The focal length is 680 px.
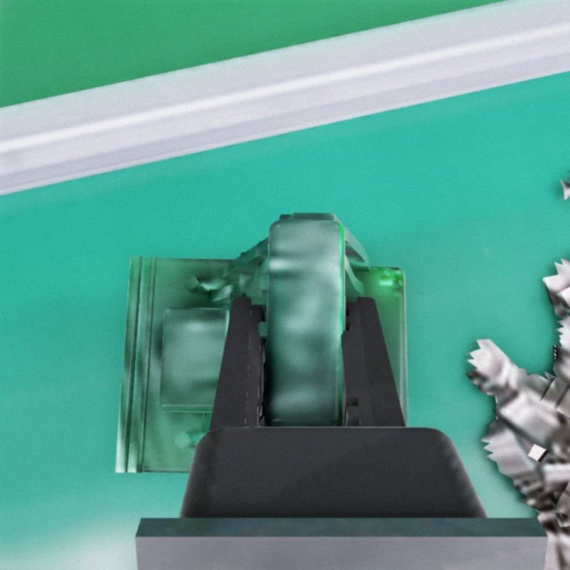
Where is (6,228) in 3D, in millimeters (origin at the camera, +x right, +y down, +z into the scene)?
(-98, -20, 239)

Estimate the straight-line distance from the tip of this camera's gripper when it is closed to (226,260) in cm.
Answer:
5.0

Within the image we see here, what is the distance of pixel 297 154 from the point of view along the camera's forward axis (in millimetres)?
246

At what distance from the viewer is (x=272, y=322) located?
0.127 m

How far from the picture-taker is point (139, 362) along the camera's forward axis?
17.6cm

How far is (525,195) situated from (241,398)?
165 millimetres

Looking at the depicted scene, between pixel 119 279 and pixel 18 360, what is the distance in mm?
43

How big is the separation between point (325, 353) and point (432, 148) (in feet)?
0.471

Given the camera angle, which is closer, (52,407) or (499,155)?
(52,407)

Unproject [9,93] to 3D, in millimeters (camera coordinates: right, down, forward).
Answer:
(-102, -71, 252)

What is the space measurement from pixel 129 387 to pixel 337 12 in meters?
0.168

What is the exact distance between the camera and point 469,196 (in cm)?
24.2

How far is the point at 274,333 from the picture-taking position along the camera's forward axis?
12.6cm

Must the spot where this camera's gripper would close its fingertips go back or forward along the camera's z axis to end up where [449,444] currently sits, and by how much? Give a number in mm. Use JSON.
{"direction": "back", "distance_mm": 80}

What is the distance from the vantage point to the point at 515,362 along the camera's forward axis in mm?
227

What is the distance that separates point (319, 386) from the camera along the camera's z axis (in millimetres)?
124

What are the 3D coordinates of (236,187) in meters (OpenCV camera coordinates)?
(-0.017, -0.035, 0.243)

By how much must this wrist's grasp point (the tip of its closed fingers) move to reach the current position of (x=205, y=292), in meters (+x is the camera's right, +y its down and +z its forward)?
(-0.025, -0.007, 0.041)

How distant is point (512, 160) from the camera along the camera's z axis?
24.5 centimetres

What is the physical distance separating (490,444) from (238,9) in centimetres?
18.3

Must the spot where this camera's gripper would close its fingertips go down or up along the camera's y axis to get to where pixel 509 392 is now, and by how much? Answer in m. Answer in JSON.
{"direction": "down", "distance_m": 0.026}

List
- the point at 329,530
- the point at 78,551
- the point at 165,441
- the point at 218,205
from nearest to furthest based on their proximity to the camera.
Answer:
the point at 329,530, the point at 165,441, the point at 78,551, the point at 218,205

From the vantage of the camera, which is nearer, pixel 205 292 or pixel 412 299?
pixel 205 292

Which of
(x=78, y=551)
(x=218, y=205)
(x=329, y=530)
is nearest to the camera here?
(x=329, y=530)

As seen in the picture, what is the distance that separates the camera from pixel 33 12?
261mm

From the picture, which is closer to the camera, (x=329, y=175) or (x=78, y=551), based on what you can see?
(x=78, y=551)

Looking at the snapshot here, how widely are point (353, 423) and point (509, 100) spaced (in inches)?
7.07
